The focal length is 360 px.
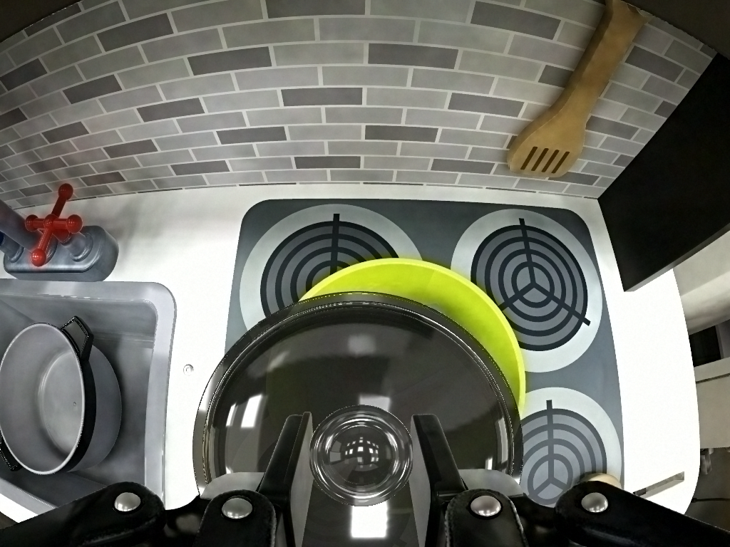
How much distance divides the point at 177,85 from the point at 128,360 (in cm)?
23.1

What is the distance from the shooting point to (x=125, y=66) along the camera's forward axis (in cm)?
13.8

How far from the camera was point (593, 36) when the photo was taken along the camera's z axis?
122mm

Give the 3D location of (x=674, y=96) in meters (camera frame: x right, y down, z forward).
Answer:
(0.189, -0.108, 0.143)

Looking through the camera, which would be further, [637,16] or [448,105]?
[448,105]

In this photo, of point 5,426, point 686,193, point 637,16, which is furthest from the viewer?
point 5,426

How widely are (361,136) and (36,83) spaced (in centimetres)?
20.9

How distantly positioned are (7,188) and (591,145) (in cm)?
48.3

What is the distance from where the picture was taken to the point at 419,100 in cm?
17.7

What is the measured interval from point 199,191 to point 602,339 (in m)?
0.308

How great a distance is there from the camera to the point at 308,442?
0.277 feet

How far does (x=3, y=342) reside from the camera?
0.221 metres

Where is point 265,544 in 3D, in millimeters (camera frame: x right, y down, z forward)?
(-14, 40, 41)

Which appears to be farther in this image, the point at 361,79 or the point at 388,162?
the point at 388,162

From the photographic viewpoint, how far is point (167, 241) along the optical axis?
0.228m

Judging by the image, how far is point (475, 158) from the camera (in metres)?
0.220

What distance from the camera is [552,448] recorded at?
0.596ft

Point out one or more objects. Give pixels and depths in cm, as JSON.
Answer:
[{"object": "red faucet handle", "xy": [64, 194], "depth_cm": 17.5}, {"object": "grey pot", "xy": [79, 383], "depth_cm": 24.4}, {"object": "wooden utensil", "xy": [556, 129], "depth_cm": 17.7}]
